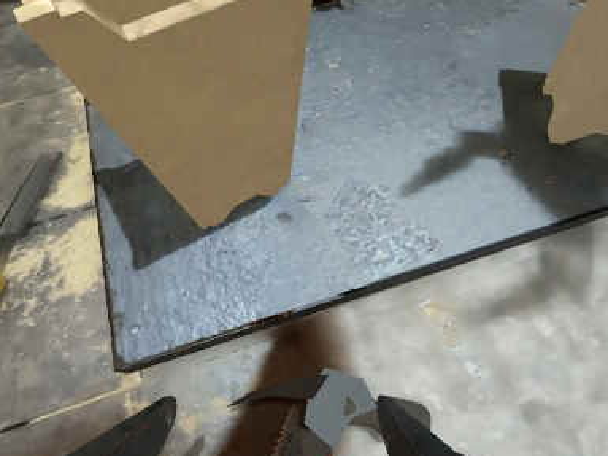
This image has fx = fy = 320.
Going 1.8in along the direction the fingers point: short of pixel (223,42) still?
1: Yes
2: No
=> 1
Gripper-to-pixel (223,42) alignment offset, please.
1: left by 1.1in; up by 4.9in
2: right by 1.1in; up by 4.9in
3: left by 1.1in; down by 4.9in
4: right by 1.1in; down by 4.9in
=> 1
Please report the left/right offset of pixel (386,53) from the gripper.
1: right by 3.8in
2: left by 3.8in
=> 1
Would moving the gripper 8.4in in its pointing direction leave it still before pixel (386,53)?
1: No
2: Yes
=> 2
